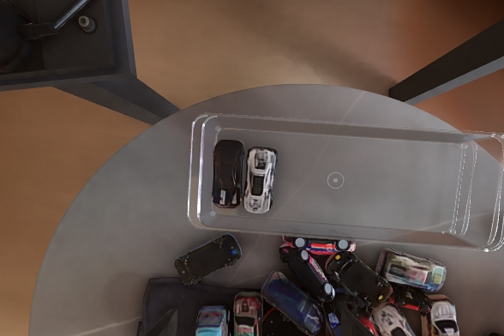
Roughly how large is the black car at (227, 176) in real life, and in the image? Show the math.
Actual size ≈ 6.7 cm
Opposite edges: (227, 208), (229, 139)
Size in the image = √((229 - 227)² + (208 - 139)²) = 69 px
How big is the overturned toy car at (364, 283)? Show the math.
Actual size ≈ 7.2 cm
Opposite edges: (330, 256), (385, 300)
Size in the image = √((385 - 330)² + (300 - 256)²) = 70 px
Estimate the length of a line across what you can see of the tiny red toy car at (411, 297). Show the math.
Actual size ≈ 3.9 cm
Opposite edges: (391, 293), (430, 302)
Size in the image = √((430 - 391)² + (302 - 293)²) = 40 px
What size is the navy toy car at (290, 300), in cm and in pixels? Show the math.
Actual size ≈ 6.9 cm
Opposite edges: (265, 280), (321, 326)
Size in the image = √((321 - 265)² + (326 - 280)²) = 72 px
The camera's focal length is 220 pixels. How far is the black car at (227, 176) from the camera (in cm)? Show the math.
Distance from the camera = focal length × actual size / size in the image = 220 × 6.7 / 69 = 21.4 cm
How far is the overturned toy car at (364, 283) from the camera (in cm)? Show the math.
Distance from the camera = focal length × actual size / size in the image = 220 × 7.2 / 70 = 22.6 cm
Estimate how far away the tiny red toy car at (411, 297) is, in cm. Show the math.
Distance from the camera = focal length × actual size / size in the image = 220 × 3.9 / 40 = 21.4 cm
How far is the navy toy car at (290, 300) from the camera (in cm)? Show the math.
Distance from the camera = focal length × actual size / size in the image = 220 × 6.9 / 72 = 21.1 cm
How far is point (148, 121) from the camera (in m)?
0.507
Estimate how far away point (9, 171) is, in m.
0.632
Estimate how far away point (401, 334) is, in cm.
21.7
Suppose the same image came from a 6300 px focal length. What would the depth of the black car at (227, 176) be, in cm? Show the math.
Distance from the camera = focal length × actual size / size in the image = 6300 × 6.7 / 69 = 611.7 cm
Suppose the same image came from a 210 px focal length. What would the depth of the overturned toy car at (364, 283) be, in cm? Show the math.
Distance from the camera = focal length × actual size / size in the image = 210 × 7.2 / 70 = 21.6 cm
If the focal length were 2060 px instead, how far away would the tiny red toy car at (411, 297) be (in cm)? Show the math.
Distance from the camera = focal length × actual size / size in the image = 2060 × 3.9 / 40 = 200.8 cm
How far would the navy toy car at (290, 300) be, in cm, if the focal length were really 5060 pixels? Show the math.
Distance from the camera = focal length × actual size / size in the image = 5060 × 6.9 / 72 = 484.9 cm
